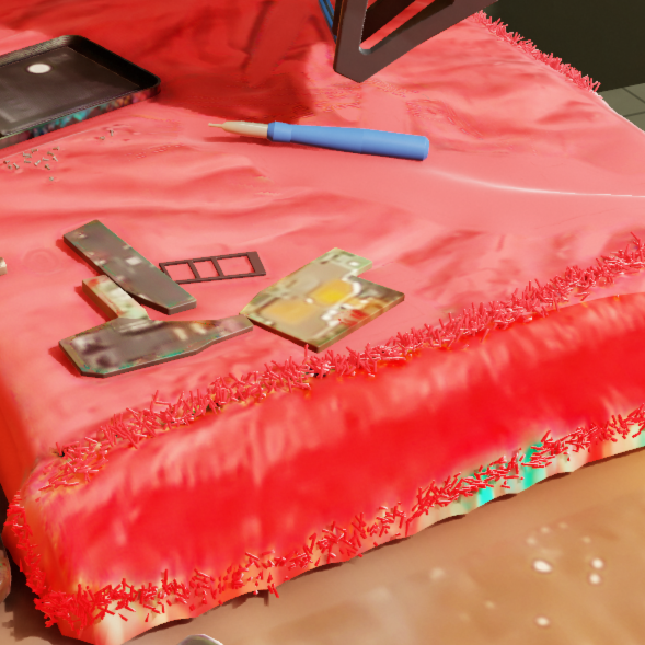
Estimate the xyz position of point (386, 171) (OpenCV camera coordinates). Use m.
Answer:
(0.028, -0.066, 0.579)

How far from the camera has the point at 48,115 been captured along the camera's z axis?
1.987ft

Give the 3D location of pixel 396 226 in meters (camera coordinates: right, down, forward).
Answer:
(0.030, -0.039, 0.538)

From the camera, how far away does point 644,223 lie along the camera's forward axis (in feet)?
1.76

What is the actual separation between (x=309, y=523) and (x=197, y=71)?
0.32 meters

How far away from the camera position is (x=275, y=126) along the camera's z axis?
59.1 centimetres

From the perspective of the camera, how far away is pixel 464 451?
17.19 inches

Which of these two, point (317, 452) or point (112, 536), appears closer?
point (112, 536)

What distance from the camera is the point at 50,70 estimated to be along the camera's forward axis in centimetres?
64.4

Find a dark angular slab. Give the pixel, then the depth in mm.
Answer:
(105, 359), 443 mm

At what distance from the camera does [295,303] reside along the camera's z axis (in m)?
0.48

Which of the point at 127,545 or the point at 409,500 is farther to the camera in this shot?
the point at 409,500

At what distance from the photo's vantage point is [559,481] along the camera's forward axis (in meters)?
0.46

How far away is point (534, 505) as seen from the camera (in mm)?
447

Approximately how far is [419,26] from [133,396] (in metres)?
0.22

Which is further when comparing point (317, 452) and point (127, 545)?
point (317, 452)

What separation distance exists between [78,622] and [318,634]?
7.1 cm

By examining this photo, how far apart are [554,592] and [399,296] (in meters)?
0.12
